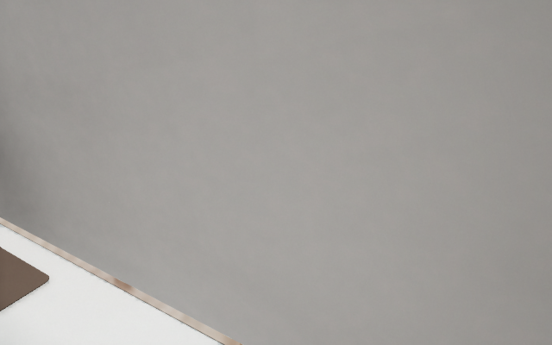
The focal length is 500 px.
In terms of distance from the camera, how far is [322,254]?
1.024 feet

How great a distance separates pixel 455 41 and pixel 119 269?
39.5 cm

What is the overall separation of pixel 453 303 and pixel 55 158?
0.38 meters

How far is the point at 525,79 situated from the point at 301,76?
109mm

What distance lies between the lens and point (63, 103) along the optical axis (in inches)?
16.71

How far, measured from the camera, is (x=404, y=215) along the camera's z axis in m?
0.26

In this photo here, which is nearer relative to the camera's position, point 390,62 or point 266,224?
point 390,62

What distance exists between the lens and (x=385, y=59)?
232 mm

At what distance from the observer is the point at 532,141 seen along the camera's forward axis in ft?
0.68

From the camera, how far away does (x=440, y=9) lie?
20.8cm

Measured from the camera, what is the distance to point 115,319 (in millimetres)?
487

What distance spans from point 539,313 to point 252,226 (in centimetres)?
17.8

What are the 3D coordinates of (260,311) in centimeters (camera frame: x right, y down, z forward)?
(-1.1, 10.5, 37.8)

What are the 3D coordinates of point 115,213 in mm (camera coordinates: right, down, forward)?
(-145, 37, 451)

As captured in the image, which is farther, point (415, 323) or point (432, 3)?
point (415, 323)

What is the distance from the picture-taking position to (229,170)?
1.087 feet

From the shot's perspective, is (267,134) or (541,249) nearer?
(541,249)

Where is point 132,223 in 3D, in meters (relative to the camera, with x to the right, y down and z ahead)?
(-0.126, 0.045, 0.440)

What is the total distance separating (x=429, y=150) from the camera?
0.24 m

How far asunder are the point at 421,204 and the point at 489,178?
0.126 ft

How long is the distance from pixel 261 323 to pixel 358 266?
0.394 feet

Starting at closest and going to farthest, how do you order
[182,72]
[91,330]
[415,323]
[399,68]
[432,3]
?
[432,3] → [399,68] → [415,323] → [182,72] → [91,330]

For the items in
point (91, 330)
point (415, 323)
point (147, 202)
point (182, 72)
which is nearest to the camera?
point (415, 323)
